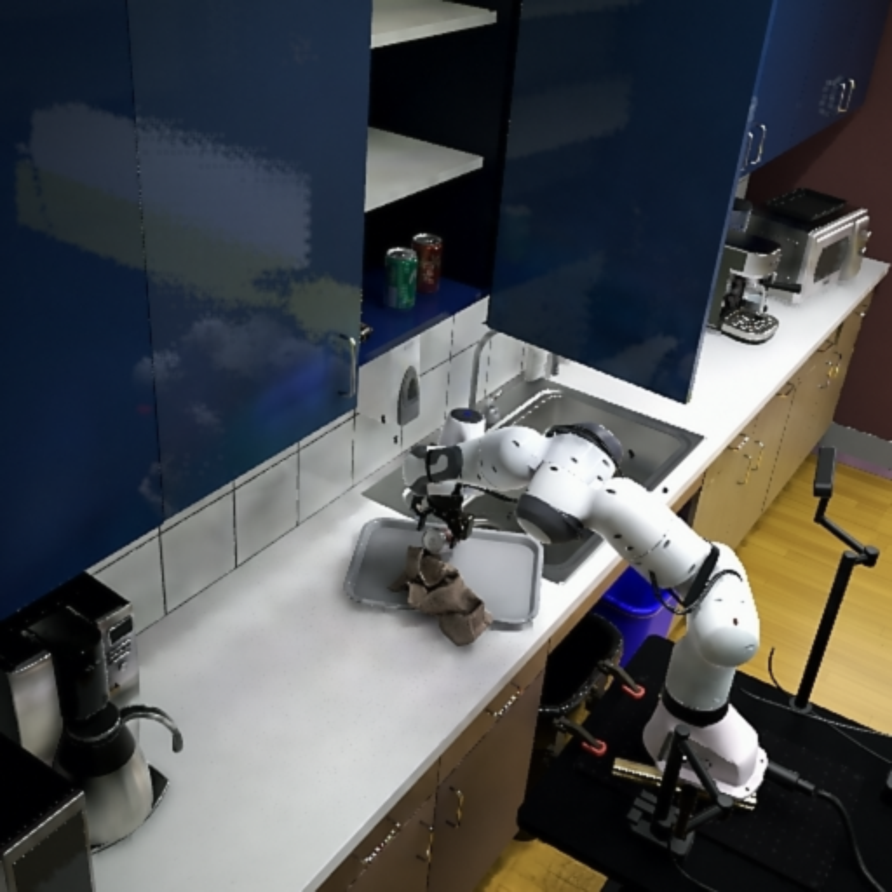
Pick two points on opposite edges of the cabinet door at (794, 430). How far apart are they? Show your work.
Physical size ≈ 60.6 cm
Edges: (766, 510), (822, 355)
Apparent size = √((822 − 766)² + (510 − 355)²) = 165 px
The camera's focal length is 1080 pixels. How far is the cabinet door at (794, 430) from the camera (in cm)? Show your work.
Distance from the camera = focal length × physical size ÷ apparent size = 1080 × 60.6 ÷ 165 = 396.7 cm
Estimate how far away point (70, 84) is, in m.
1.12
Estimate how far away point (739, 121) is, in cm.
165.1
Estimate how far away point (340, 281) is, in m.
1.64
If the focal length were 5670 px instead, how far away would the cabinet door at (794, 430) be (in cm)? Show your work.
Distance from the camera = focal length × physical size ÷ apparent size = 5670 × 60.6 ÷ 165 = 2082.4 cm
